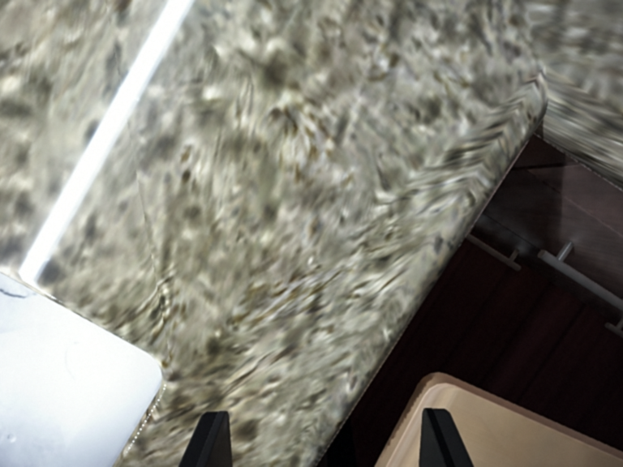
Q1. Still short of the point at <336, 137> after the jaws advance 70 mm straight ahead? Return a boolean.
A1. true

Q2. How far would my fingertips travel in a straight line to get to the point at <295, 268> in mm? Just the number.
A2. 98

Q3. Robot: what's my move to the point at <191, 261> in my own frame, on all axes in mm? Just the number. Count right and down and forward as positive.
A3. [-66, -17, +94]

